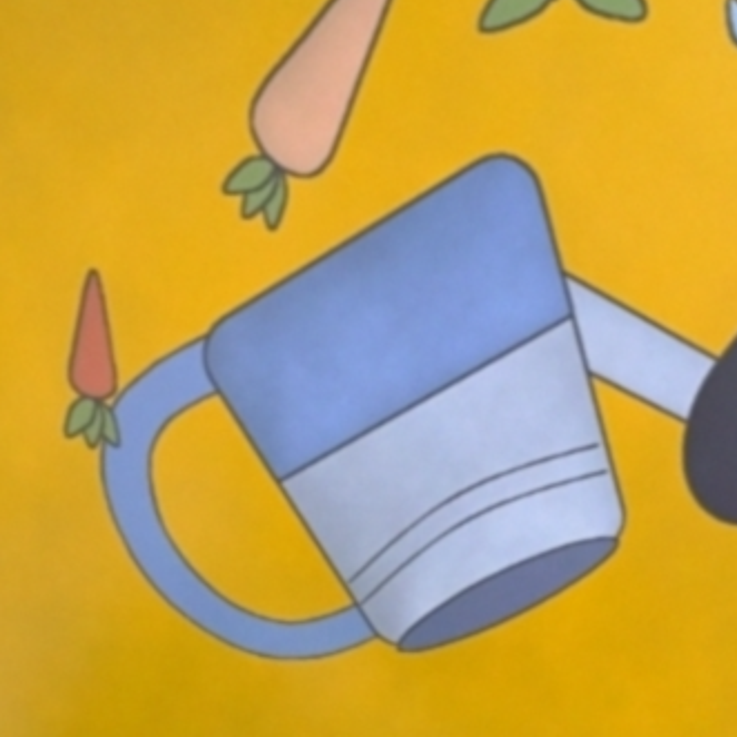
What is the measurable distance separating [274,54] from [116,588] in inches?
2.32

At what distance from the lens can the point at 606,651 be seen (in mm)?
54

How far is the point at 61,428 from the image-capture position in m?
0.054

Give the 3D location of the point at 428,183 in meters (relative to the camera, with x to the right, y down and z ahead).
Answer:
(0.006, -0.015, 0.053)

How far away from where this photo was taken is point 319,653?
0.054 meters

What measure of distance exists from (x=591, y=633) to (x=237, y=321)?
0.188 ft

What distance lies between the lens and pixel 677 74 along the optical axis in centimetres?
5.3

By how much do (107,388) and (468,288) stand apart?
0.132ft

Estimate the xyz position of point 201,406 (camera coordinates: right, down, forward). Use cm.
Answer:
(-1.8, 0.6, 5.4)

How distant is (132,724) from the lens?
55mm

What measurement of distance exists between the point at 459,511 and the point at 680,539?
1.08 inches

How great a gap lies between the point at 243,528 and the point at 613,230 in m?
0.051

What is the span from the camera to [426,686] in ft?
0.178

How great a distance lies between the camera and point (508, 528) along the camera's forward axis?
0.176ft

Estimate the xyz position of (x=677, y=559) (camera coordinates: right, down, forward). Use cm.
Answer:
(3.8, 2.5, 5.4)

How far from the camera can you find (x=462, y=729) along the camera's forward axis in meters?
0.054

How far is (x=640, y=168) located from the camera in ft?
0.174
